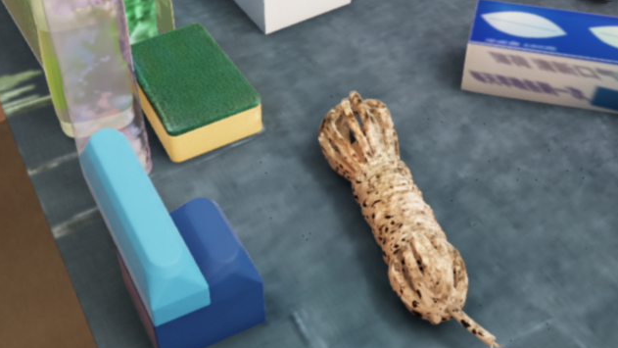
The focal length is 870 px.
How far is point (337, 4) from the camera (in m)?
0.737
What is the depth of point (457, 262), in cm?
50.2
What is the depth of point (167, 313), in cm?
46.0
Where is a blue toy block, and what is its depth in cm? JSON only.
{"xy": [178, 288], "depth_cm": 45.3}
